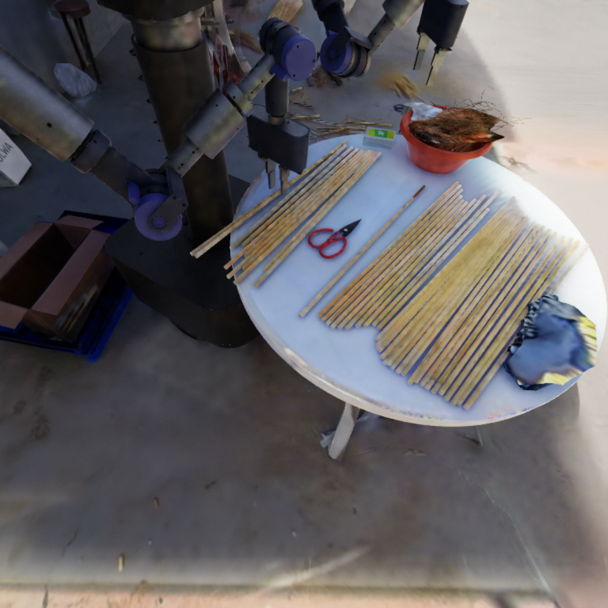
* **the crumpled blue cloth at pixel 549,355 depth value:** 61.1 cm
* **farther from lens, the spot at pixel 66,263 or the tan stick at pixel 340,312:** The spot at pixel 66,263
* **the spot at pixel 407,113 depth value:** 96.6 cm
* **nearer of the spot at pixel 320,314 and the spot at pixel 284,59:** The spot at pixel 284,59
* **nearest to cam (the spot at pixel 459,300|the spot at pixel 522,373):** The spot at pixel 522,373
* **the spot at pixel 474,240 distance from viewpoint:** 81.5 cm
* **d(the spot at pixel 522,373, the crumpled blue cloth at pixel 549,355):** 6.1 cm
